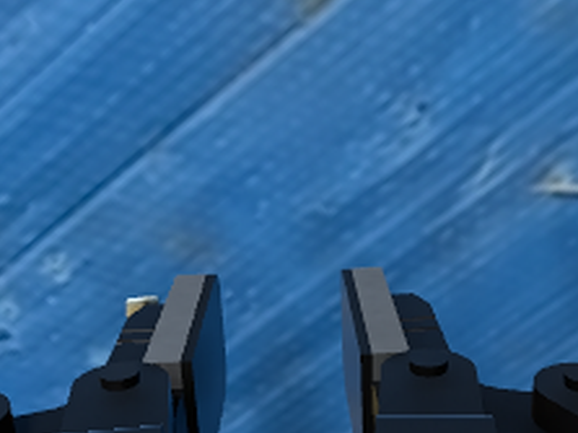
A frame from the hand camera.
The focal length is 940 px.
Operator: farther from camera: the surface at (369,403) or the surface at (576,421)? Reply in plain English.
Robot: Between the surface at (576,421) and the surface at (369,403), the one that lies farther from the camera is the surface at (369,403).
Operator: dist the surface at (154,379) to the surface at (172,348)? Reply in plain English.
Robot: In the real scene, the surface at (154,379) and the surface at (172,348) are separated by 1.1 centimeters, point to point.
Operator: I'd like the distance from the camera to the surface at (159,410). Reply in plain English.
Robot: The depth at the surface at (159,410) is 10.9 centimeters.
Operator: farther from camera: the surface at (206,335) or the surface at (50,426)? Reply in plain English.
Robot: As for the surface at (206,335) and the surface at (50,426), the farther away is the surface at (206,335).
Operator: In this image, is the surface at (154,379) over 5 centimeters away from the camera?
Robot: yes
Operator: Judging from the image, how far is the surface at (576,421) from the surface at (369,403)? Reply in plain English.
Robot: Between the surface at (576,421) and the surface at (369,403), the distance is 3.1 centimeters.
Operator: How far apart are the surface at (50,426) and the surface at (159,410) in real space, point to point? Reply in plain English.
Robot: From the surface at (50,426) to the surface at (159,410) it is 1.7 centimeters.
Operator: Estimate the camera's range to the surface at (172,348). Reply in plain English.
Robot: Relative to the camera, the surface at (172,348) sits at a depth of 12.8 centimeters.
